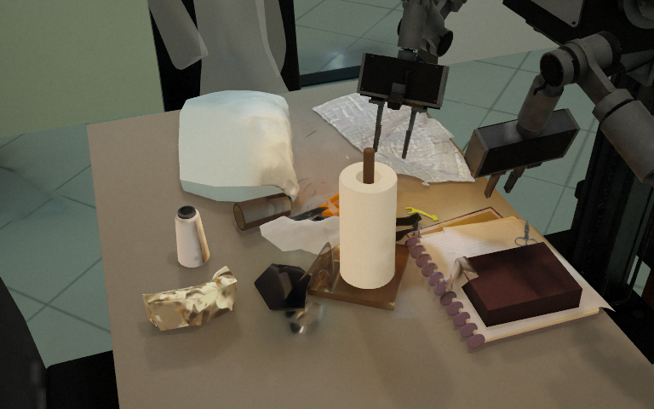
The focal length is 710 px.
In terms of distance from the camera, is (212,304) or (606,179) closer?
(212,304)

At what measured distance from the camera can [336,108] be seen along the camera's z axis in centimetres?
173.7

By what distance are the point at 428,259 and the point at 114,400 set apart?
2.318 feet

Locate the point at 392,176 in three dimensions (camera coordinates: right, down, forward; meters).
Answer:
(0.105, -0.044, 1.127)

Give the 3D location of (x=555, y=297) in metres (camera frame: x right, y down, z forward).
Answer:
(0.369, 0.150, 1.138)

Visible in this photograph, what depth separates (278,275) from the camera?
124.2 centimetres

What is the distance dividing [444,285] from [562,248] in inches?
37.16

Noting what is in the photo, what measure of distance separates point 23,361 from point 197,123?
60.3 centimetres

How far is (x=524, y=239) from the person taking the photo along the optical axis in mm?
1305

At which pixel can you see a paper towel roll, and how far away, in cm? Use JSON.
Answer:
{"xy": [365, 217], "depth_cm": 111.9}

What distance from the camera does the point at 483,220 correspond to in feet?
4.501

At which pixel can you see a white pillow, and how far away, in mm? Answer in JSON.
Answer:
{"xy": [238, 129], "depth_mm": 1496}

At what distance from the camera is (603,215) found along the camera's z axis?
66.67 inches

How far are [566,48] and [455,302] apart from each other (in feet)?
1.438

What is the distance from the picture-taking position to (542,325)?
3.736 feet

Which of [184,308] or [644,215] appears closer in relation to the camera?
[184,308]

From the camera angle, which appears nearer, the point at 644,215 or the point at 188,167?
the point at 188,167

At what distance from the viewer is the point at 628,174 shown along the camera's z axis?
1.558 metres

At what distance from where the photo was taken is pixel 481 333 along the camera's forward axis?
44.25 inches

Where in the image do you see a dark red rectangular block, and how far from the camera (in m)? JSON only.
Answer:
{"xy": [530, 279], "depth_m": 1.165}
